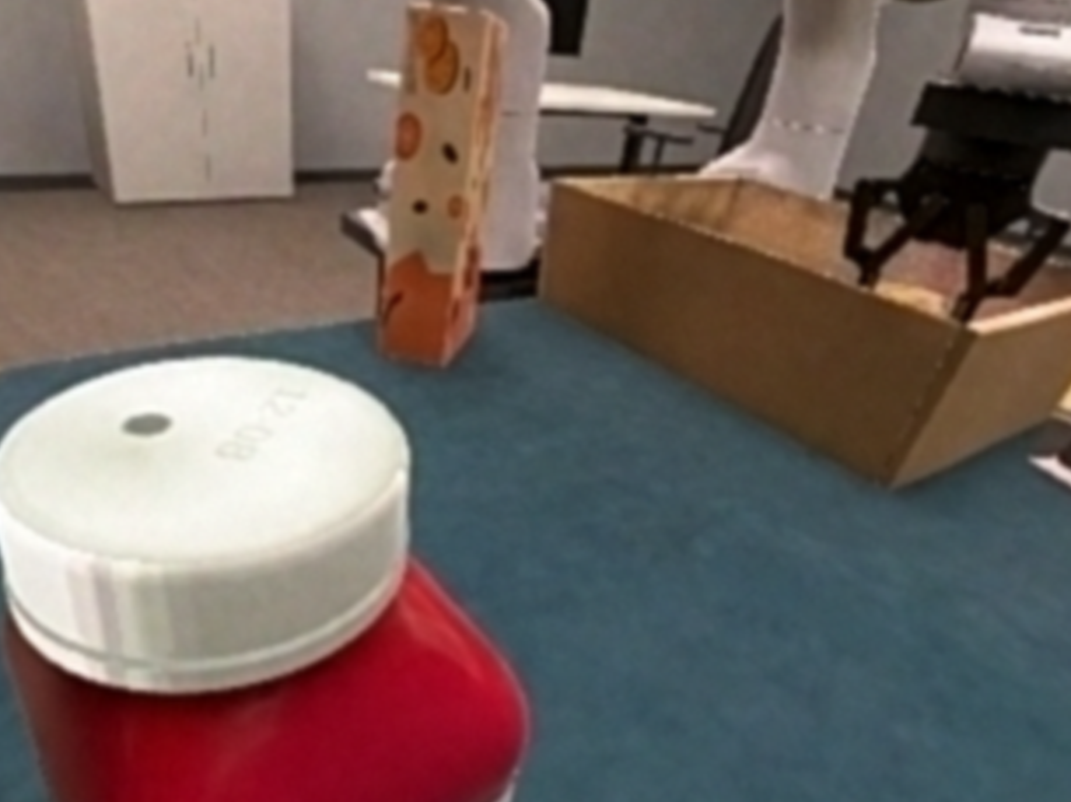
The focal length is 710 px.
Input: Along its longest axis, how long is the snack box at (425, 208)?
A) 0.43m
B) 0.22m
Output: B
